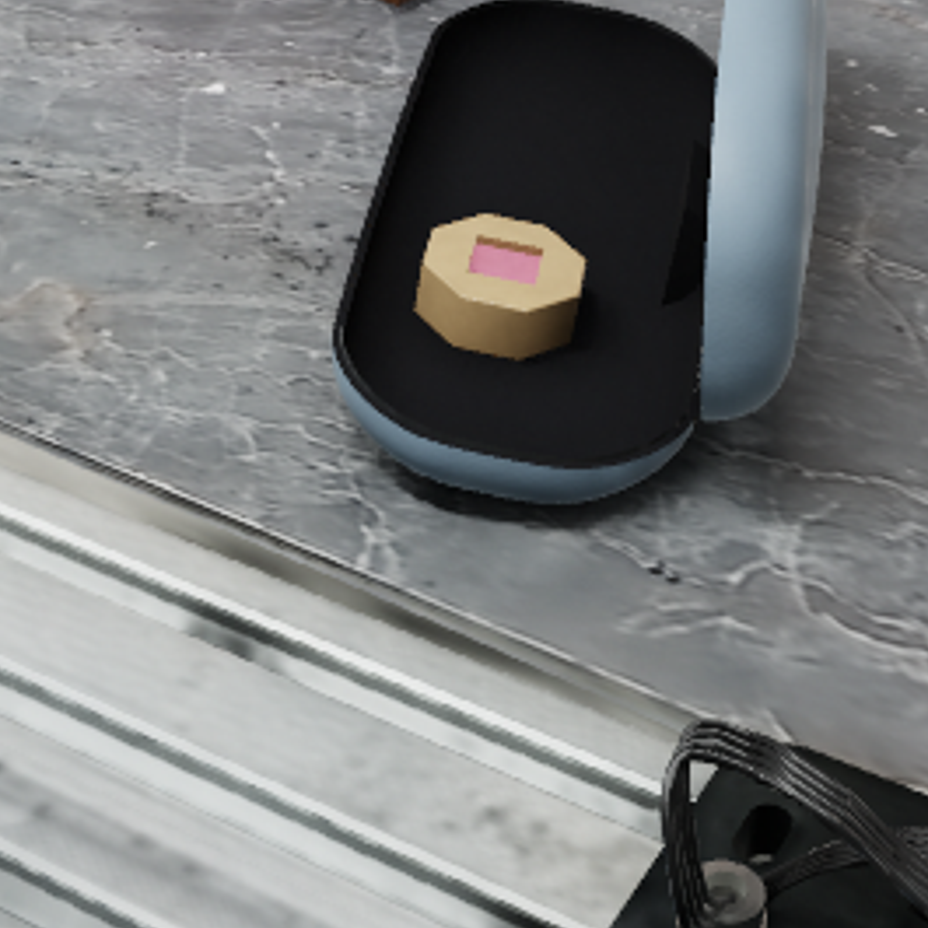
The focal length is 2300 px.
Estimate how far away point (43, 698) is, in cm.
36.8
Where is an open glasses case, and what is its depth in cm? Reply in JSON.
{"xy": [698, 222], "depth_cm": 43.6}
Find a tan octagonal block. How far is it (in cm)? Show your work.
Position in the image: (537, 274)
Opposite edges: (420, 270), (577, 302)
Size in the image = sqrt((577 - 420)**2 + (302 - 270)**2) = 160 px
Actual size ~ 3.0 cm
Distance from the camera = focal length * actual size / size in the image = 2300 * 3.0 / 160 = 43.1 cm
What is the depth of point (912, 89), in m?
0.529
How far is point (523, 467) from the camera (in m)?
0.385
